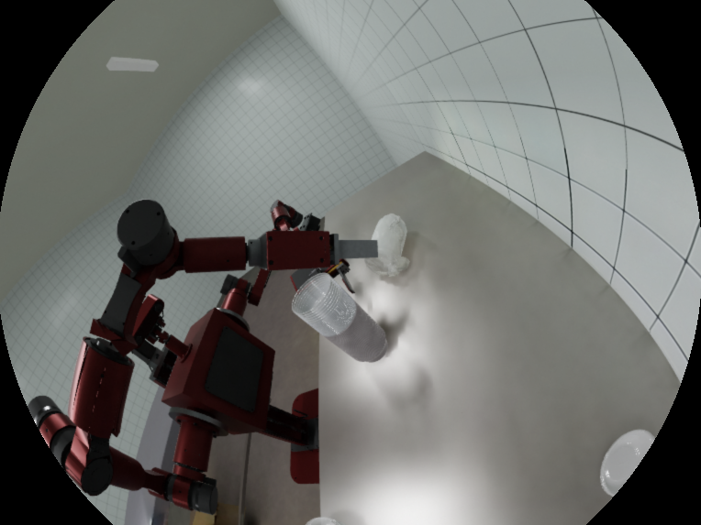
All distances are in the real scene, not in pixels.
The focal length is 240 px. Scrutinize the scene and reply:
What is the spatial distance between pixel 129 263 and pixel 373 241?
308 millimetres

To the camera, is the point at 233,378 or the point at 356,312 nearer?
the point at 356,312

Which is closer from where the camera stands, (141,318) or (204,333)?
(141,318)

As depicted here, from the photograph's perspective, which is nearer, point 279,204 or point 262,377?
point 262,377

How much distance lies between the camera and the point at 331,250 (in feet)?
0.979

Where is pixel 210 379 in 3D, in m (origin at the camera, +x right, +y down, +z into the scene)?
(-0.364, 0.305, 0.509)

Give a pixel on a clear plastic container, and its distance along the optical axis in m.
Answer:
[310, 293], 0.547 m

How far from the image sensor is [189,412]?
1.372ft

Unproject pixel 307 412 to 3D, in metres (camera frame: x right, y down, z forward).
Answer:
(-0.228, 0.807, 1.120)

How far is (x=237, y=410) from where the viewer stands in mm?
522

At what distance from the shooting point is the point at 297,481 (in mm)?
818

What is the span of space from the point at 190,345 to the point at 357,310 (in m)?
0.495

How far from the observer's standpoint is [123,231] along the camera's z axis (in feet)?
0.545

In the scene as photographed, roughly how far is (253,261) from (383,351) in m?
0.421

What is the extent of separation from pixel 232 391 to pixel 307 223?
0.529 meters

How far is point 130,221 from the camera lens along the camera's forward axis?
0.173 m

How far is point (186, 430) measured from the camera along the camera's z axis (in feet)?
1.333

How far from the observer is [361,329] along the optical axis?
0.518 m
